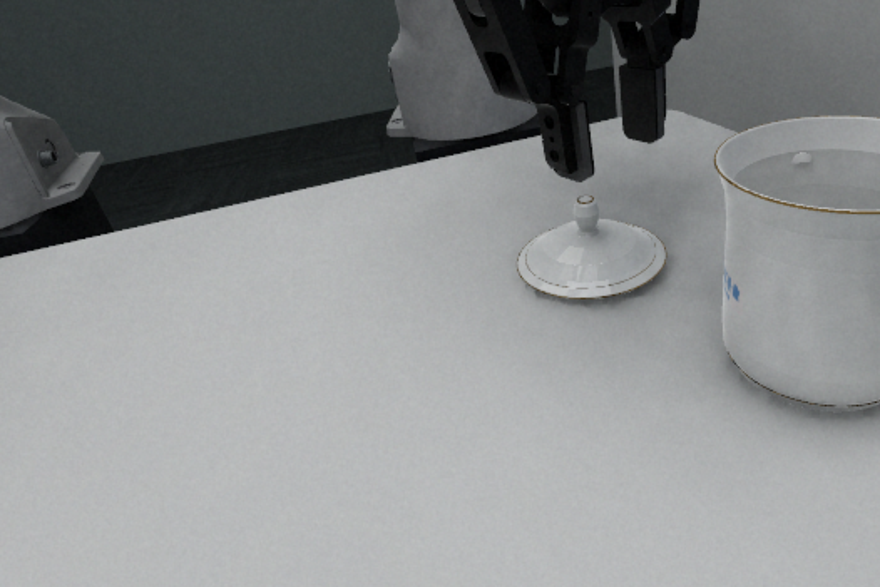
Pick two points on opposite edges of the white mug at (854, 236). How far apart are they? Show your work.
Physical size ~ 12.3 cm
Edge pixels: (854, 115), (854, 411)
Size in pixels = 411 - 115 = 296 px
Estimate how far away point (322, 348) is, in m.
0.327
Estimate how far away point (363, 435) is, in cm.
26.7
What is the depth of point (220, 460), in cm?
26.6
